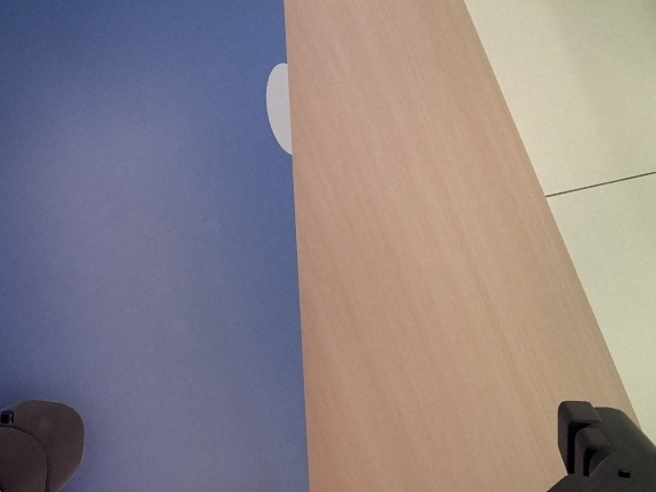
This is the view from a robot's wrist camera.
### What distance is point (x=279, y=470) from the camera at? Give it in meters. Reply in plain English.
The camera is 0.227 m from point (x=279, y=470).

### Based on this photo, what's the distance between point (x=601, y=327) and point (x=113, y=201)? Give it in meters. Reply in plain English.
About 0.548 m, straight-line.

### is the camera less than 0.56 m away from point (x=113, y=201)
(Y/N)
Y

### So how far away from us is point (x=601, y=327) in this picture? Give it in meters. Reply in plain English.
Point (x=601, y=327) sits about 0.675 m away.

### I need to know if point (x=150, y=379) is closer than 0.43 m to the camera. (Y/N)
Y

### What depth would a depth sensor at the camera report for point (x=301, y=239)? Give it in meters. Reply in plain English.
It's 0.316 m away.

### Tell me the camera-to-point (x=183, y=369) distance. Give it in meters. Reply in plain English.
Somewhere near 0.219 m.

